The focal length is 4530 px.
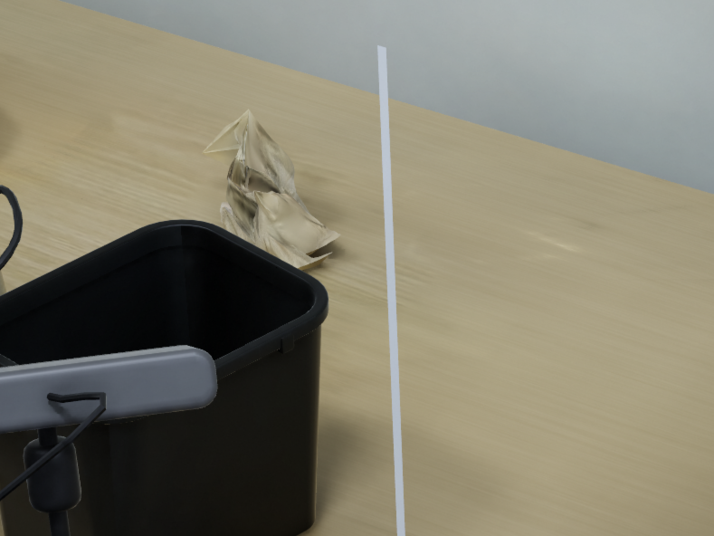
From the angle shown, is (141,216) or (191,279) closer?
(191,279)

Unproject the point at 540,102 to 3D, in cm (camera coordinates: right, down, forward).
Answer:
(12.8, -11.5, 316.5)

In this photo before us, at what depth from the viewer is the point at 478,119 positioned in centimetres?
320.6

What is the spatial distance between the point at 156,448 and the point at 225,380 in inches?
2.25

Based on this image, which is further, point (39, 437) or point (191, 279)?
point (191, 279)

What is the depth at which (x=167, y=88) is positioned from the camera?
10.492ft

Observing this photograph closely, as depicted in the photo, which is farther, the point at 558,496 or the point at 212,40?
the point at 212,40

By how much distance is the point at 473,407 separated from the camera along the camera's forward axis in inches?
111.40

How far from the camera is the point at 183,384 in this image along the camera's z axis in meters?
2.307

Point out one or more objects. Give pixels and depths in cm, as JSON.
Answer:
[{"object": "brown crumpled paper", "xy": [267, 226], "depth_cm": 297.1}]

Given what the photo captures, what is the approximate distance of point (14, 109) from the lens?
3.180 m

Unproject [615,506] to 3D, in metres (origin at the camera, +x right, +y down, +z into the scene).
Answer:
(0.156, 0.144, 2.730)

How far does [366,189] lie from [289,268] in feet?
1.317

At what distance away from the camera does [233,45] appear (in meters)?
3.311

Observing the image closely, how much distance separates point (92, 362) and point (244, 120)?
711 millimetres

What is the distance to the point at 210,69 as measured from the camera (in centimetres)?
322.0

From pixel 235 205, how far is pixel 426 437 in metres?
0.261

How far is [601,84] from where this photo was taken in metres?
3.126
